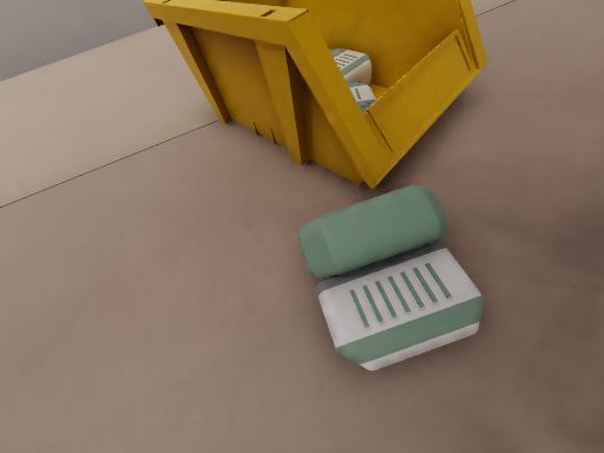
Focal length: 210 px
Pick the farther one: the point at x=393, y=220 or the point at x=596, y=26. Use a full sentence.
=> Of the point at x=393, y=220 and the point at x=596, y=26, the more distant from the viewpoint is the point at x=596, y=26.
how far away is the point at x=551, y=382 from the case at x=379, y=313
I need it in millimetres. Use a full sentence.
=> As the crow flies, the case at x=379, y=313 to the point at x=551, y=382 is 62 mm.
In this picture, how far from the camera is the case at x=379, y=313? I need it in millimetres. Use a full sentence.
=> Seen from the camera, the case at x=379, y=313 lies at a depth of 71 mm.
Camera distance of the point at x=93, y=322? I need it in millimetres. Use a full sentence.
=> The z-distance from the camera to the point at x=93, y=322 is 108 mm.
